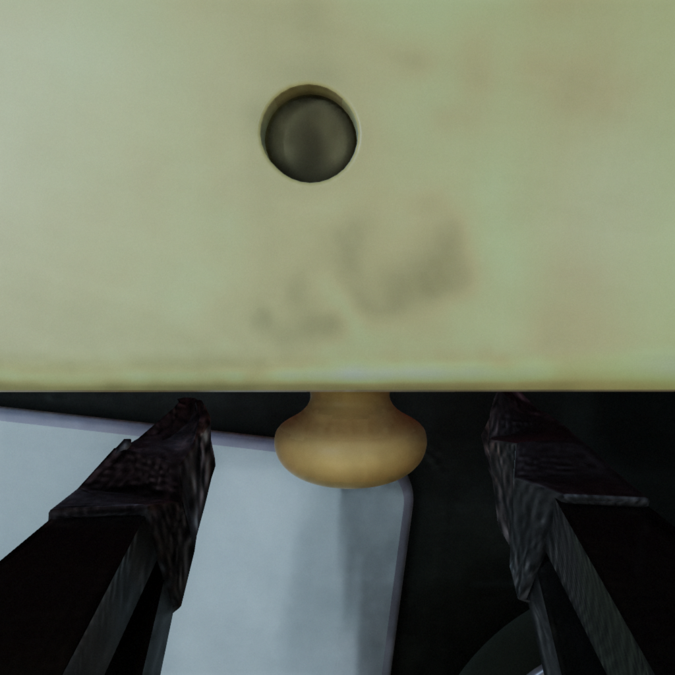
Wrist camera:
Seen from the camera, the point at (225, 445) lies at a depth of 174mm.
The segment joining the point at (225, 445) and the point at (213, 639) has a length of 46mm.
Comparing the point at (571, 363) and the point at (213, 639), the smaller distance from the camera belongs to the point at (571, 363).
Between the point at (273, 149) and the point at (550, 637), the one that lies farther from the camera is the point at (550, 637).
